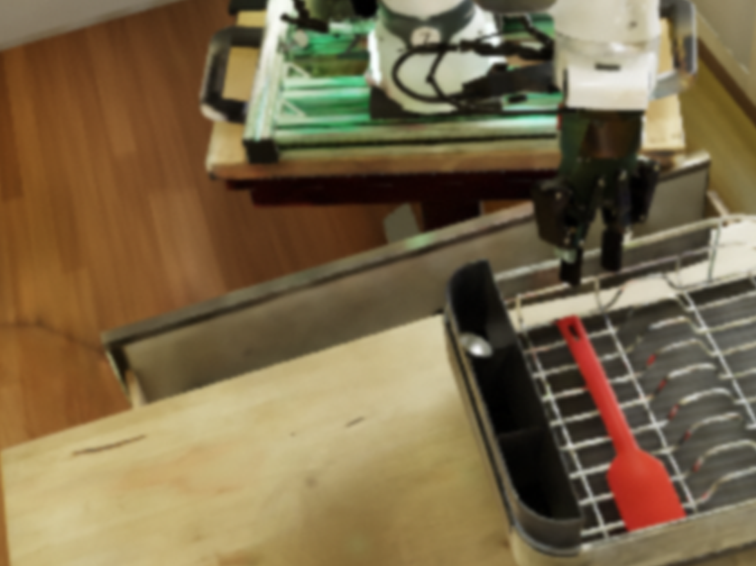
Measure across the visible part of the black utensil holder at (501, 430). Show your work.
True span ≈ 6.9 cm
Edges: (473, 420), (542, 397)
Span in pixels = sqrt((542 - 473)^2 + (420 - 397)^2) = 73 px
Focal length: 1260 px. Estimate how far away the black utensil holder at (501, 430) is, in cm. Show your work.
Depth = focal length * true span / span in pixels = 1260 * 6.9 / 73 = 119.1 cm
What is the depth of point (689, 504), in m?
1.164
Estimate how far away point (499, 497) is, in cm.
112.7
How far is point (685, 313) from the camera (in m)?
1.353
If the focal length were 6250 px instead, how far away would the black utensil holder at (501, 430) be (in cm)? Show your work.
Depth = focal length * true span / span in pixels = 6250 * 6.9 / 73 = 590.8 cm
